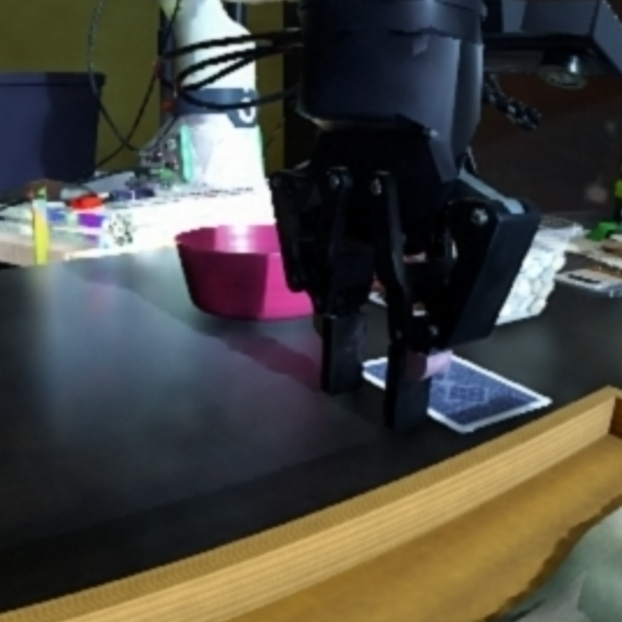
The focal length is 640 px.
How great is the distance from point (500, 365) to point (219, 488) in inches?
7.39

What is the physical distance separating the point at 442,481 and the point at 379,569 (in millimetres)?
32

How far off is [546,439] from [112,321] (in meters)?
0.287

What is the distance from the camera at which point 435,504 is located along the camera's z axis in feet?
0.599

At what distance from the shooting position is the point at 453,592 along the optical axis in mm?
157

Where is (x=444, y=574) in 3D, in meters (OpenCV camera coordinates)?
(0.037, 0.072, 0.164)

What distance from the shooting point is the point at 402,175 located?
0.774ft

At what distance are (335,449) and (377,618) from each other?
0.106 m

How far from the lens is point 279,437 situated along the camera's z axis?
25.9 centimetres

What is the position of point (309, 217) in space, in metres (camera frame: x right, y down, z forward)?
(0.000, -0.046, 0.312)

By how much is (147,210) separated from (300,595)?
632 mm

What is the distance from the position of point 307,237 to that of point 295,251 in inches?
0.40

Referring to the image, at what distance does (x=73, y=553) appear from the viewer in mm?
177

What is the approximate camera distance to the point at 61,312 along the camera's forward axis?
16.56 inches

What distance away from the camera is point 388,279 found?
0.243 m

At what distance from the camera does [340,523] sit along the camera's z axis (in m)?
0.160

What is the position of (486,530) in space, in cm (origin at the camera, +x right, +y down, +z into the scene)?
(5.4, 6.7, 18.4)

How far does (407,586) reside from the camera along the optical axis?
160 millimetres
